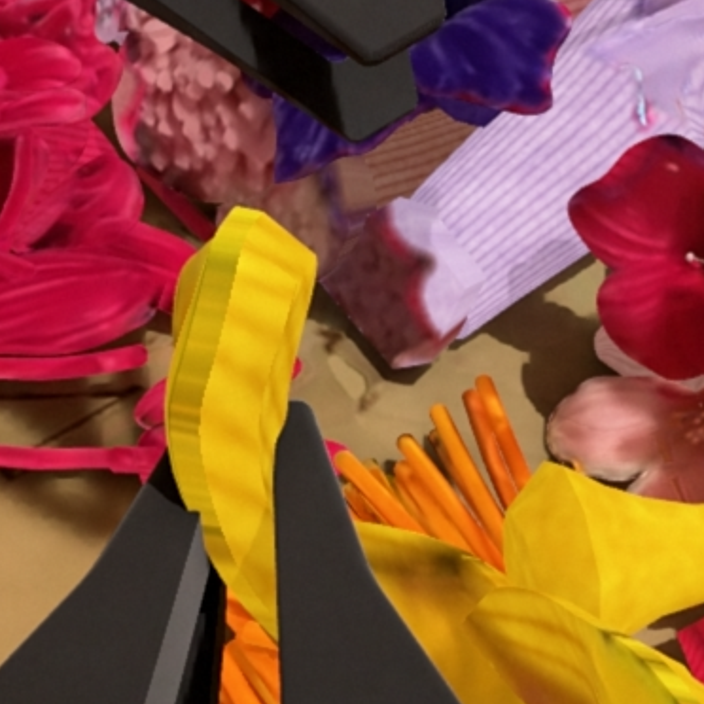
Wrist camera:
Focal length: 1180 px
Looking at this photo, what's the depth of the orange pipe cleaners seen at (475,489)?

35.9 cm.

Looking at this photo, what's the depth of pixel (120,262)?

41.1 cm.

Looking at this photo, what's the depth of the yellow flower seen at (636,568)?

16.3 cm.

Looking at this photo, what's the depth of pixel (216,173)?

44.5 cm.

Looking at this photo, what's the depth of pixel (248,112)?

41.8 cm.

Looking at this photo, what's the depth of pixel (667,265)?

39.8 cm.

